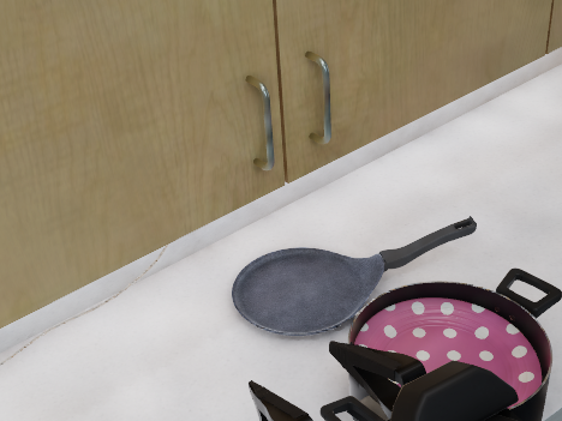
Which is further into the scene, the blue-grey flat pan at column 308, row 293 or the surface at column 353, row 132?
A. the surface at column 353, row 132
B. the blue-grey flat pan at column 308, row 293
-> B
Please report the distance between the lens and the surface at column 458, row 336.
A. 3453 millimeters
B. 2003 millimeters
C. 674 millimeters
D. 1162 millimeters
-> D
Where along the depth axis is the pot at column 536, row 336, counting from the camera?
A. 1124 millimeters
B. 746 millimeters
C. 495 millimeters
-> A
how much behind the surface at column 6, row 227 is the surface at column 69, row 301
A. 141 millimeters
B. 532 millimeters
C. 273 millimeters
-> B
